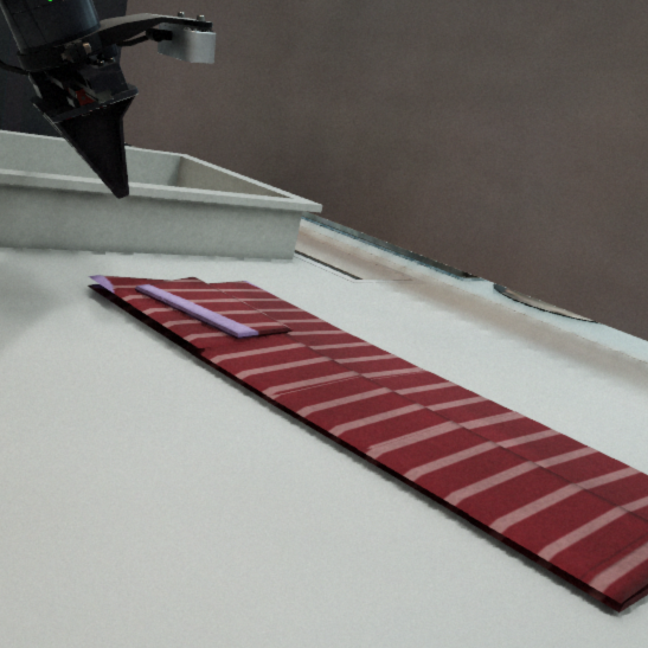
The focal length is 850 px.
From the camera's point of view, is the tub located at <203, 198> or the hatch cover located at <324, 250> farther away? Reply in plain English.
The hatch cover sits farther back.
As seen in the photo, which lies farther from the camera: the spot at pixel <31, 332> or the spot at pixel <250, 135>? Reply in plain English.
The more distant is the spot at pixel <250, 135>.
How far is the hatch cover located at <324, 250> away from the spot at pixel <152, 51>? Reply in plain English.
Around 597 mm, point to point.
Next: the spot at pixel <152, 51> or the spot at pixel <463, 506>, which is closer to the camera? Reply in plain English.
The spot at pixel <463, 506> is in front.
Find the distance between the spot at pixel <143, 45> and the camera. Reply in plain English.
The depth is 1415 mm.
